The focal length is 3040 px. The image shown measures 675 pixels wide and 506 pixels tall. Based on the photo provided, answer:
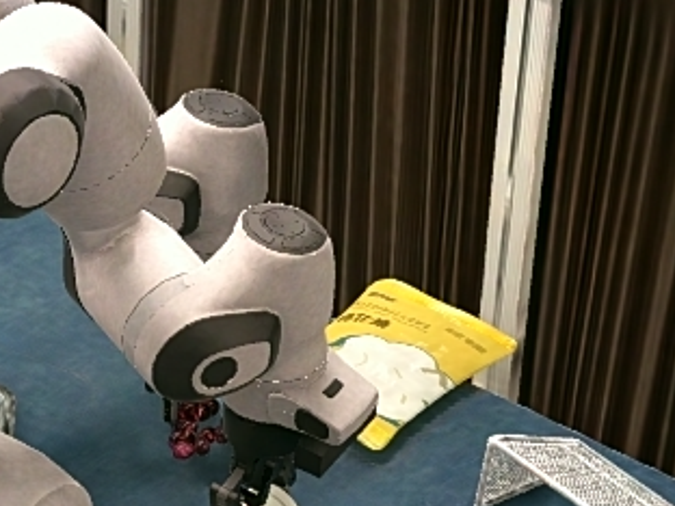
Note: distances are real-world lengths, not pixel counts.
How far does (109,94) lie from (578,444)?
0.877m

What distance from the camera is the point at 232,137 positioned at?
8.731 feet

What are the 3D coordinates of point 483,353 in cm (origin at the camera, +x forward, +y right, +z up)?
(300.0, 14.4, -9.9)

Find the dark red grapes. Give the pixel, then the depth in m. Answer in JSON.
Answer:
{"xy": [187, 429], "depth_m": 2.820}

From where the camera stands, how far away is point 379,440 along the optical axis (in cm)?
287.6

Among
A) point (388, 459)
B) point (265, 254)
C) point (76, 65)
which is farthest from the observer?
point (388, 459)

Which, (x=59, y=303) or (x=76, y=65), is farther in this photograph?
(x=59, y=303)

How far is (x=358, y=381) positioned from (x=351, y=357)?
476 millimetres

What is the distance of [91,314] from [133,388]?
544 millimetres

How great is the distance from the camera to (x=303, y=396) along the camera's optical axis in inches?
96.33

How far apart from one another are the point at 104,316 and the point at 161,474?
47.1 cm

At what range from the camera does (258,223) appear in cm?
238.0

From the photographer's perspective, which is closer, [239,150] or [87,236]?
[87,236]

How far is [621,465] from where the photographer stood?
9.489ft

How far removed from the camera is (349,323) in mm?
3021

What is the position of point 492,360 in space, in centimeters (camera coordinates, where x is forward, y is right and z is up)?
(300.0, 15.3, -10.6)

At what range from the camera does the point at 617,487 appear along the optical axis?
2783mm

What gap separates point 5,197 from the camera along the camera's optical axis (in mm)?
2008
